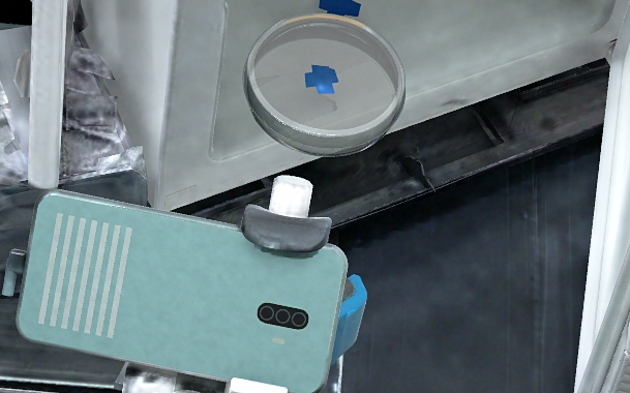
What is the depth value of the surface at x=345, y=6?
1.70 m

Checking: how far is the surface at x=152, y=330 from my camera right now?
1.34 m

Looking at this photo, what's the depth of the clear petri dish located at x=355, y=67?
1.65 m

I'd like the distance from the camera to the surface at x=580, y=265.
1.70 m

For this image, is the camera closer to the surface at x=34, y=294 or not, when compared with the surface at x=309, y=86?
yes

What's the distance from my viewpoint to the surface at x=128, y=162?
1.57 m

